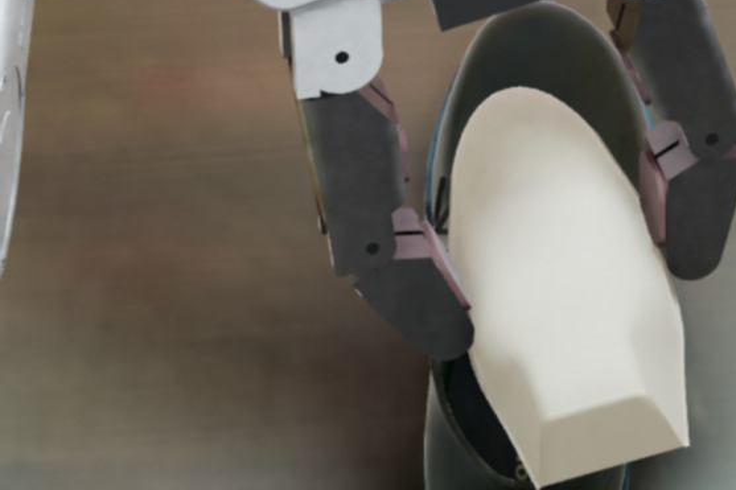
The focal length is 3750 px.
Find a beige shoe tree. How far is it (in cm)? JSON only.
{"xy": [549, 346], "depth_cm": 132.6}
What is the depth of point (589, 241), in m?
1.347
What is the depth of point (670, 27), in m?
1.305
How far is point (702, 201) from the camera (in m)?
1.349
